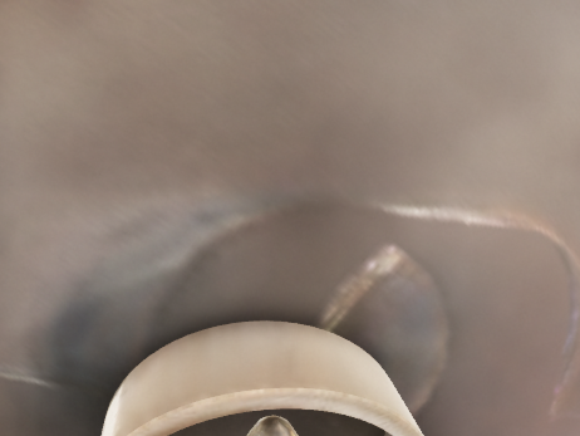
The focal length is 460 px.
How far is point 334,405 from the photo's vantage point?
0.087 m

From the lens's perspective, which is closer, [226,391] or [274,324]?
[226,391]

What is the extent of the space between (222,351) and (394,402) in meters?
0.040

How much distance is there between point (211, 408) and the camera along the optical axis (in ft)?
0.270

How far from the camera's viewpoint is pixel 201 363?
0.094 meters

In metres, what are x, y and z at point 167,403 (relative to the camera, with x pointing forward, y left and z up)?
(0.084, 0.024, -0.037)

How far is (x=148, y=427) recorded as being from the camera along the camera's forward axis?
81mm

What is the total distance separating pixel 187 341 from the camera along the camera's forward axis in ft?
0.345

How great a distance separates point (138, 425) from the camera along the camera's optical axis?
82 mm

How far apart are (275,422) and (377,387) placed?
0.024 metres

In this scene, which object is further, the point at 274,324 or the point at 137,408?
the point at 274,324

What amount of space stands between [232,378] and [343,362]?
0.027 meters

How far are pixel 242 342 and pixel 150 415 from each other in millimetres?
27

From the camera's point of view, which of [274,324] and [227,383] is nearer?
[227,383]

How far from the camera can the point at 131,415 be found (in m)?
0.088

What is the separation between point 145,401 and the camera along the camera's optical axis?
0.293 feet

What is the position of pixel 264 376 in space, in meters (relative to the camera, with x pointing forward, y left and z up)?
(0.088, 0.005, -0.031)
